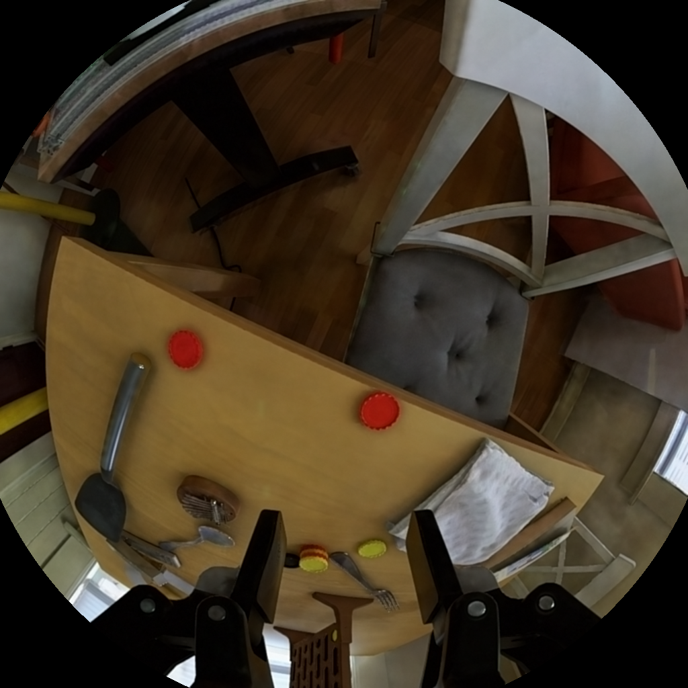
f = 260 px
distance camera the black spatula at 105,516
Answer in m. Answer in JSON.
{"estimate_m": 0.199}
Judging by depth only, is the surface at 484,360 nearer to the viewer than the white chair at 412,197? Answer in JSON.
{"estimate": false}
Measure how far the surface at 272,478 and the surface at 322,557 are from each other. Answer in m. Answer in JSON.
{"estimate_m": 0.122}
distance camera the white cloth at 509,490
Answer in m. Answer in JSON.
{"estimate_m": 0.204}
